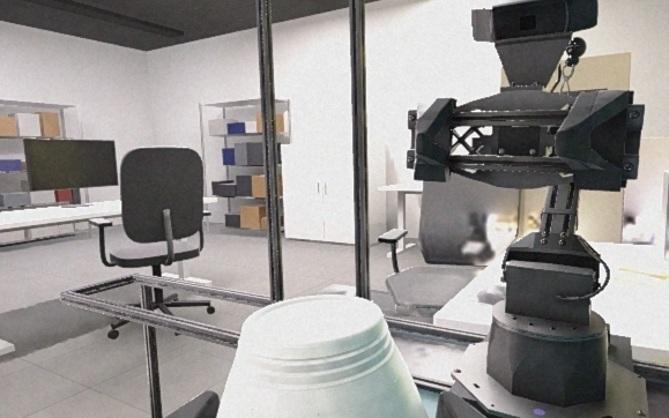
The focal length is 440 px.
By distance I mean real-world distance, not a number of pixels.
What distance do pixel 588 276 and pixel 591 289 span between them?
0.014 meters

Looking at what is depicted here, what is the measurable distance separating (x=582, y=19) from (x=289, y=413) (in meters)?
0.349

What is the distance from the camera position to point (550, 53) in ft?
1.071

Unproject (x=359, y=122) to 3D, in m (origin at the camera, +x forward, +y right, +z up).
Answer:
(0.745, 0.044, 0.145)

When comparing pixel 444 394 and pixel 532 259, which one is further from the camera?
pixel 532 259

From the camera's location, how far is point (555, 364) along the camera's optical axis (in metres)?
0.444

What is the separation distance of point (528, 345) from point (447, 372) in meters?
0.185

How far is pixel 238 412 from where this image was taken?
0.293 feet

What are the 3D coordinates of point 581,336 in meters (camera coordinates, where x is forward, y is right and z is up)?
(0.437, 0.253, -0.131)

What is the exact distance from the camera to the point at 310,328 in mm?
96

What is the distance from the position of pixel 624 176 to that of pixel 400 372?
234 mm

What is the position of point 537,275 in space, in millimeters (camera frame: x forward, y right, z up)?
(483, 228, -75)

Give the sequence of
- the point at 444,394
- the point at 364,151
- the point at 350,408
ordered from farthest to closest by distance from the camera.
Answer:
the point at 364,151 → the point at 444,394 → the point at 350,408

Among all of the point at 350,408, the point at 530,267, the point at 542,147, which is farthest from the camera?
the point at 530,267

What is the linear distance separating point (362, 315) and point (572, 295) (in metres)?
0.448

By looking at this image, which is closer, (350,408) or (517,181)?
(350,408)

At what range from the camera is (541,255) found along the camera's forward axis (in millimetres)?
512

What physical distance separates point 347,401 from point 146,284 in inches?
45.15

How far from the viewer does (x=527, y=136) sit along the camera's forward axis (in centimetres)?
31.3

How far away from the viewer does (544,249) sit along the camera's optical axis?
0.507 m

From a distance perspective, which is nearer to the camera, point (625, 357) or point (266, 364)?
point (266, 364)

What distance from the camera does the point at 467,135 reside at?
0.340 m

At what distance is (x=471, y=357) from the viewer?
0.565 metres
